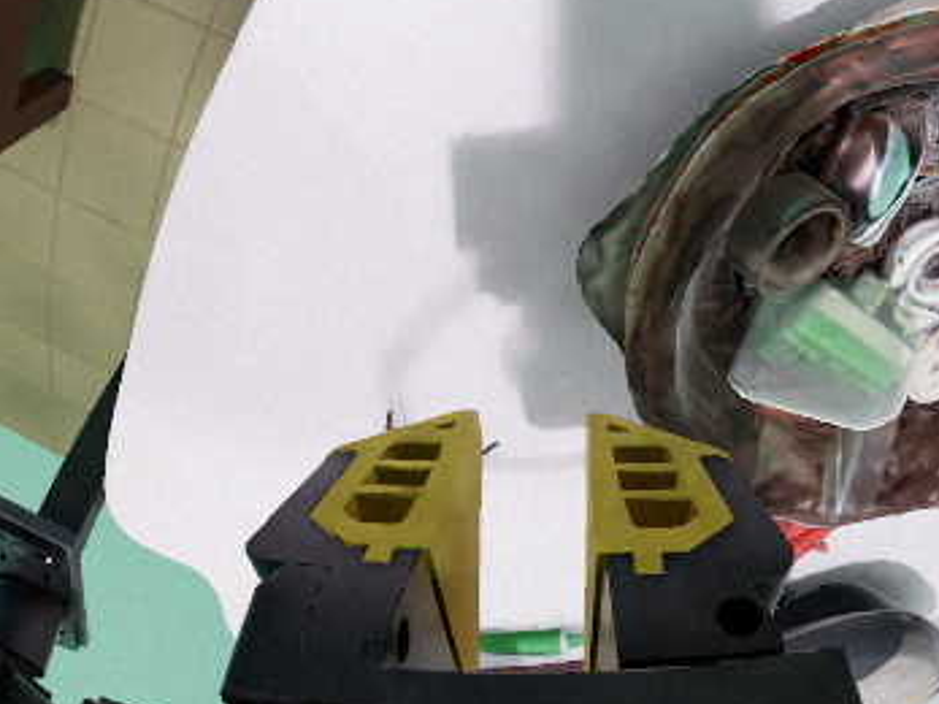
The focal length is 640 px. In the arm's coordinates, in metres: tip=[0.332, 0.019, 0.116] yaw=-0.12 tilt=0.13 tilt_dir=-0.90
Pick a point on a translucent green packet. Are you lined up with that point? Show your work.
Translucent green packet: pixel (799, 337)
Going straight down, the gripper lands at: (515, 213)
Offset right in the picture ≈ 0.098 m
Offset up in the picture ≈ -0.026 m
Picture right, in the arm's axes = (cos(yaw), sin(yaw)) = (cos(-0.12), sin(-0.12)) = (0.993, -0.120)
Picture up, in the arm's axes = (-sin(yaw), cos(yaw)) = (0.120, 0.993)
Move = offset right × picture right + offset up × picture up = 0.098 × (0.993, -0.120) + (-0.026) × (0.120, 0.993) = (0.094, -0.038) m
Goal = tip + move = (0.332, 0.019) + (0.094, -0.038) = (0.426, -0.019) m
Distance to move = √(0.094² + (-0.038)²) = 0.101 m
Lined up (within 0.02 m)? 0.101 ≥ 0.02, so no
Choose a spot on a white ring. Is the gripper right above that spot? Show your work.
White ring: pixel (910, 253)
Going straight down, the gripper lands at: (515, 213)
Offset right in the picture ≈ 0.155 m
Offset up in the picture ≈ -0.007 m
Picture right, in the arm's axes = (cos(yaw), sin(yaw)) = (cos(-0.12), sin(-0.12)) = (0.993, -0.120)
Picture up, in the arm's axes = (-sin(yaw), cos(yaw)) = (0.120, 0.993)
Move = offset right × picture right + offset up × picture up = 0.155 × (0.993, -0.120) + (-0.007) × (0.120, 0.993) = (0.153, -0.026) m
Goal = tip + move = (0.332, 0.019) + (0.153, -0.026) = (0.485, -0.007) m
Distance to move = √(0.153² + (-0.026)²) = 0.155 m
Lined up (within 0.02 m)? 0.155 ≥ 0.02, so no
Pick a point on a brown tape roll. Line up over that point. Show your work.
Brown tape roll: pixel (826, 231)
Going straight down, the gripper lands at: (515, 213)
Offset right in the picture ≈ 0.110 m
Offset up in the picture ≈ 0.006 m (measured in the arm's xy plane; from this camera angle, the point appears below the landing spot)
Picture right, in the arm's axes = (cos(yaw), sin(yaw)) = (cos(-0.12), sin(-0.12)) = (0.993, -0.120)
Picture up, in the arm's axes = (-sin(yaw), cos(yaw)) = (0.120, 0.993)
Move = offset right × picture right + offset up × picture up = 0.110 × (0.993, -0.120) + 0.006 × (0.120, 0.993) = (0.110, -0.007) m
Goal = tip + move = (0.332, 0.019) + (0.110, -0.007) = (0.442, 0.012) m
Distance to move = √(0.110² + (-0.007)²) = 0.110 m
Lined up already (within 0.02 m)? 0.110 ≥ 0.02, so no
